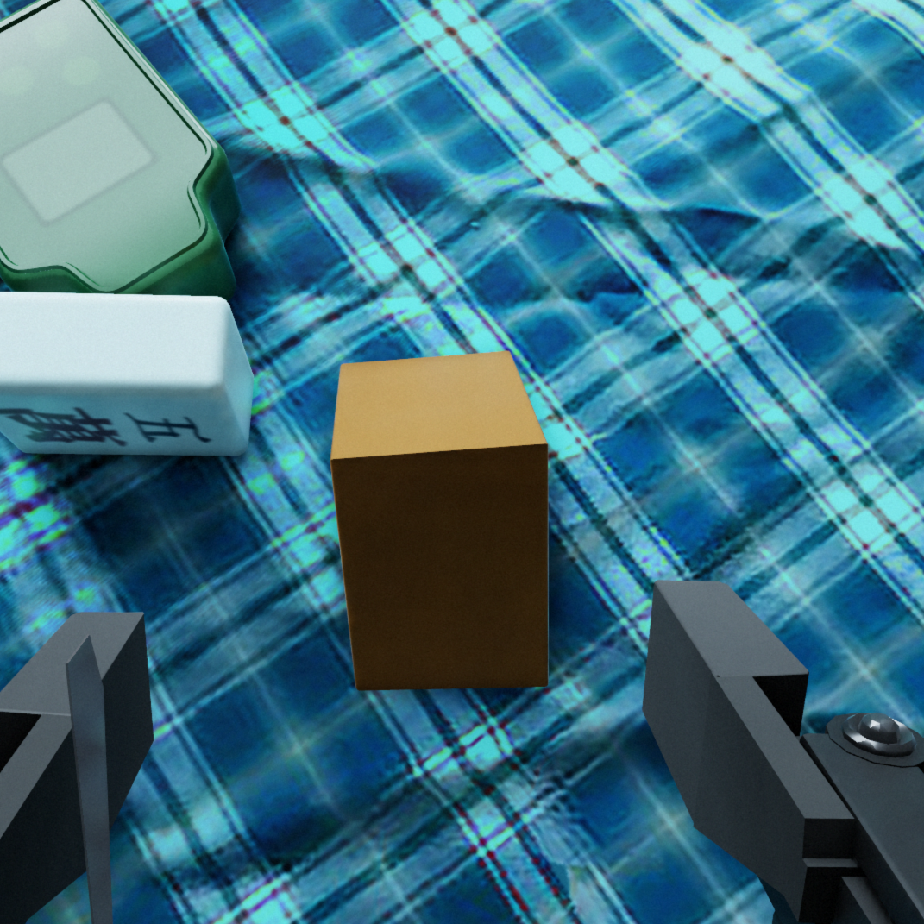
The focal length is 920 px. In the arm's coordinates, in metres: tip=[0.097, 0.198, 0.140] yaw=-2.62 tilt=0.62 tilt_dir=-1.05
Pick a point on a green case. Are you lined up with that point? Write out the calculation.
Green case: at (74, 121)
Going straight down, the gripper lands at: (401, 710)
Offset right in the picture: about -0.055 m
Offset up in the picture: about 0.095 m
Picture right, in the arm's axes = (cos(yaw), sin(yaw)) = (cos(-2.62), sin(-2.62)) = (-0.867, -0.498)
Picture up, in the arm's axes = (-sin(yaw), cos(yaw)) = (0.498, -0.867)
Move = offset right * picture right + offset up * picture up = -0.055 * (-0.867, -0.498) + 0.095 * (0.498, -0.867) = (0.095, -0.055) m
Target = tip + move = (0.097, 0.198) + (0.095, -0.055) = (0.192, 0.143) m
Length of the move = sqrt(0.095^2 + (-0.055)^2) = 0.110 m
Lined up (within 0.02 m)? 0.110 >= 0.02, so no
